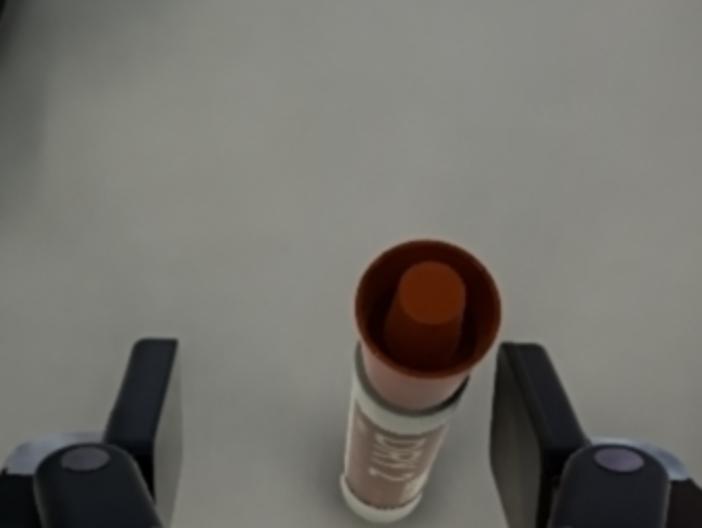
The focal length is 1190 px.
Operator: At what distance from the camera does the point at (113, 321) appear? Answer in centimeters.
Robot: 27.2 cm
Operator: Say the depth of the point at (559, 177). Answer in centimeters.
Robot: 28.7 cm
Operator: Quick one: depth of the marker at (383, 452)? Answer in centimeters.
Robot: 19.5 cm
